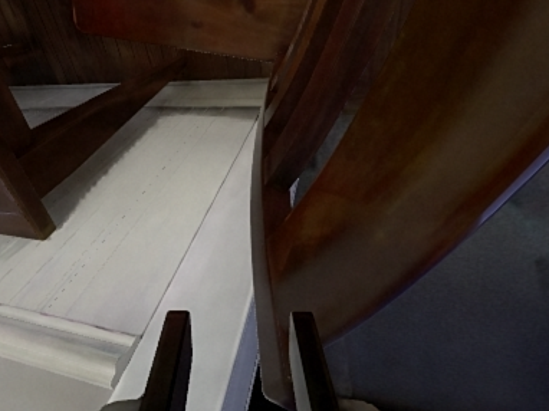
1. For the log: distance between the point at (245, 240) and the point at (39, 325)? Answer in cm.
They're about 29.3cm apart.
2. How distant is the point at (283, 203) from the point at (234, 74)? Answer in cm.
~89.8cm
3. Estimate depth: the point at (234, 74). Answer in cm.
The depth is 104.4cm.
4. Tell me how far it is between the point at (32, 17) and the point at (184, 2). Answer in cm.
I get 93.9cm.
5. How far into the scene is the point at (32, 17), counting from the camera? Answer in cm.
Roughly 101.8cm from the viewpoint.
